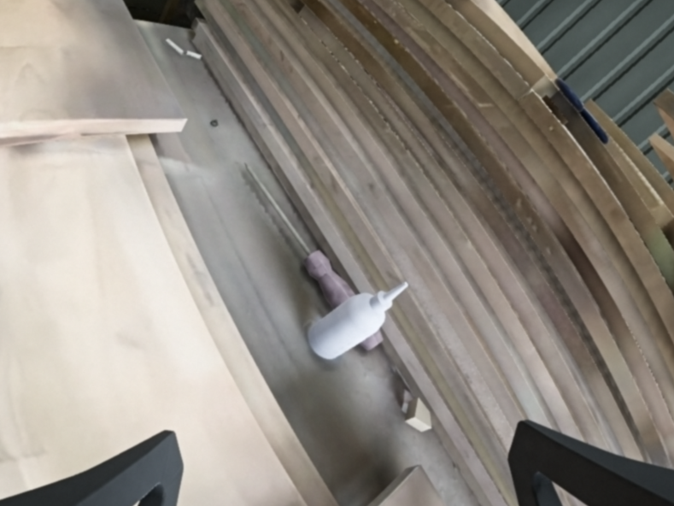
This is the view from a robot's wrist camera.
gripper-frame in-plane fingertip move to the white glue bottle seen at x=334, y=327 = Right 0.001 meters / down 0.085 meters
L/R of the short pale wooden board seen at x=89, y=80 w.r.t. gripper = Left
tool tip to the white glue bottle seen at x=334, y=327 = 0.265 meters
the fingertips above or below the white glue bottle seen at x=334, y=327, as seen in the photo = Below
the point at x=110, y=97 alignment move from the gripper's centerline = Left 0.205 meters / up 0.125 meters
